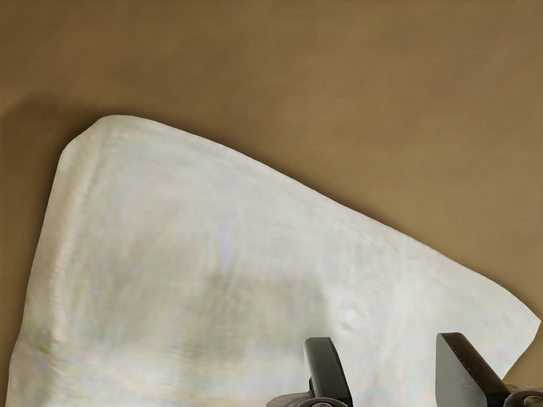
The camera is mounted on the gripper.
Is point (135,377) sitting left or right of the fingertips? Left
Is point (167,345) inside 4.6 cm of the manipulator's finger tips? No
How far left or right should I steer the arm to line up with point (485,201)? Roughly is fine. 0.04 m right
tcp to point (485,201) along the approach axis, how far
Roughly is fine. 0.04 m
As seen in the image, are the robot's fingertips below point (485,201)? Yes
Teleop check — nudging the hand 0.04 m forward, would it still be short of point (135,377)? No
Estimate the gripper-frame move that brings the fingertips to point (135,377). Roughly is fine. 0.07 m left / 0.01 m down / 0.02 m forward
